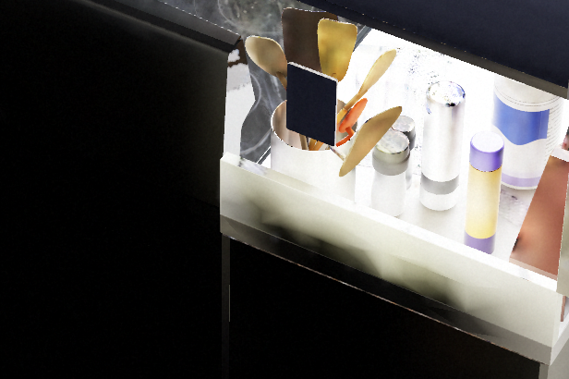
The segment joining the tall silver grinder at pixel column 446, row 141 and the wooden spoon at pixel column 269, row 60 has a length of 0.9 ft.
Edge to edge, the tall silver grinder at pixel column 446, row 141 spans 0.2 ft.
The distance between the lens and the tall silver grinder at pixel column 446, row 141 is 13.4 ft.
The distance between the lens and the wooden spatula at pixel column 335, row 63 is 13.5 ft.
